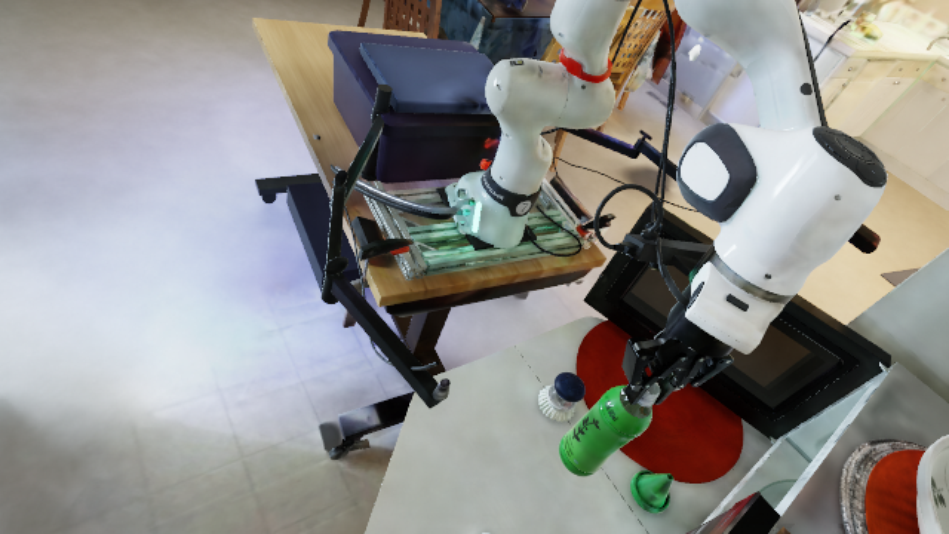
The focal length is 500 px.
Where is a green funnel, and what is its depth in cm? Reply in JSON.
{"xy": [642, 488], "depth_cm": 85.4}
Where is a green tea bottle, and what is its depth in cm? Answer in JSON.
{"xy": [599, 445], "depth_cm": 67.1}
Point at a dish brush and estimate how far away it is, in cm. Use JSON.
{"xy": [570, 392], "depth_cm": 87.5}
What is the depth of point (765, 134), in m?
0.467
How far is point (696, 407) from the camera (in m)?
1.035
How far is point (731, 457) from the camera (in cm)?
97.2
